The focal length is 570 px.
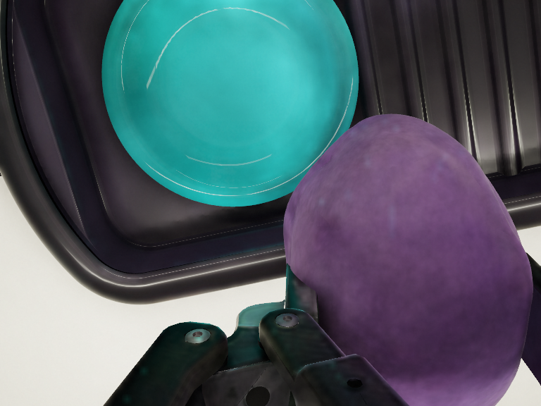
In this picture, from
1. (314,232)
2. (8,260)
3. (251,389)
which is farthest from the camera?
(8,260)

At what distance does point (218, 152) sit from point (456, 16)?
0.358 feet

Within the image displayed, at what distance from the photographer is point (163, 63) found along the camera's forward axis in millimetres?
230

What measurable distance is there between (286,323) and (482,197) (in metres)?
0.06

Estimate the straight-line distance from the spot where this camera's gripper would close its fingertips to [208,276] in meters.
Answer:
0.09

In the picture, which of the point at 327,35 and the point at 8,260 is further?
the point at 8,260

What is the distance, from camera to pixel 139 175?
0.25m

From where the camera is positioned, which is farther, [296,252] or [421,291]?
[296,252]

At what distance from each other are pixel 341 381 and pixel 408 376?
41 millimetres

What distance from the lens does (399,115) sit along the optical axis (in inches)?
5.68

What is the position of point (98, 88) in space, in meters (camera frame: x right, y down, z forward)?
(-0.071, -0.047, 0.237)

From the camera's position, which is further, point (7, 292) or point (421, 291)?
point (7, 292)

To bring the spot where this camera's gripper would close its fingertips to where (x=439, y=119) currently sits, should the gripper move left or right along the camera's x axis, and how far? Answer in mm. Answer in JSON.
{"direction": "right", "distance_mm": 31}

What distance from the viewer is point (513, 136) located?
23.7 centimetres

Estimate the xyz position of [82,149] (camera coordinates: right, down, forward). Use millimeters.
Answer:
(-79, -22, 241)

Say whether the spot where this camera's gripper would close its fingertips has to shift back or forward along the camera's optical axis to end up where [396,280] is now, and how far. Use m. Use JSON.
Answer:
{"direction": "back", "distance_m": 0.043}

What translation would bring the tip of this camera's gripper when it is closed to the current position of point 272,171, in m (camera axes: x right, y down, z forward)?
(-0.037, -0.034, 0.065)

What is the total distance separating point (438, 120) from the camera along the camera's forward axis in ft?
0.78

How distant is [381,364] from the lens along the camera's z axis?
0.13m

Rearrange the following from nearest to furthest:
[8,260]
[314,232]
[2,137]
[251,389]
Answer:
[251,389] → [314,232] → [2,137] → [8,260]

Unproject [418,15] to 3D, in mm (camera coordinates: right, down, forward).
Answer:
(58, -74, 226)

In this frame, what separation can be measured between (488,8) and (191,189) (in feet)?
0.45

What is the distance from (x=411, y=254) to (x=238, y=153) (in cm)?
12.6

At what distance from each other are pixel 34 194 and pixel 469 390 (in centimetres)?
16.7

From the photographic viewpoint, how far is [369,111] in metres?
0.23

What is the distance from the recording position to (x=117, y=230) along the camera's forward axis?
0.25m

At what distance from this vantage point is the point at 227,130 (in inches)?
9.34
